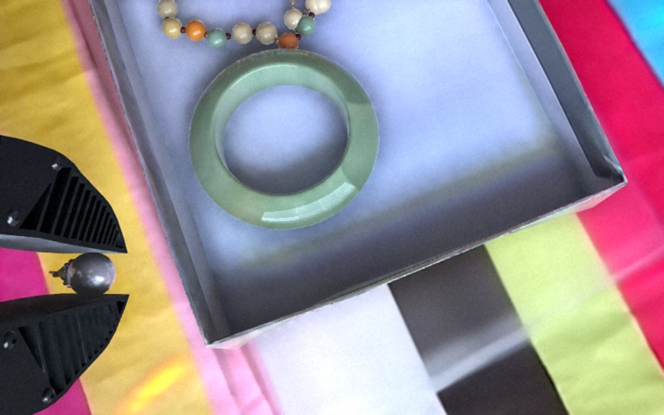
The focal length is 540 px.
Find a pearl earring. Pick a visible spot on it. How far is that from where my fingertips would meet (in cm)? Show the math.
Where the fingertips would meet: pixel (87, 273), depth ≈ 17.7 cm
Pearl earring: pixel (88, 278), depth ≈ 16.5 cm
Ahead = object depth - fingertip depth = 16.5 - 17.7 = -1.2 cm
Right of the fingertips ≈ 0.6 cm
Down from the fingertips ≈ 0.0 cm
Straight-line distance = √(ahead² + right² + down²) = √((-1.2)² + 0.6² + 0.0²) = 1.3 cm
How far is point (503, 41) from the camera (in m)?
0.258
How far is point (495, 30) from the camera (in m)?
0.260
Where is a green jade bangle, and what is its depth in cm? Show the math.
Position in the image: (318, 199)
Edge pixels: (217, 205), (350, 73)
Apparent size = √((350 - 217)² + (205 - 73)²) = 187 px
Real size ≈ 8.2 cm
Depth = focal length · real size / apparent size = 540 · 8.2 / 187 = 23.7 cm
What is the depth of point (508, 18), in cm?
25.1
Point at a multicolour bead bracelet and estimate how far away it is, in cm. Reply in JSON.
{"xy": [295, 15], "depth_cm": 25.1}
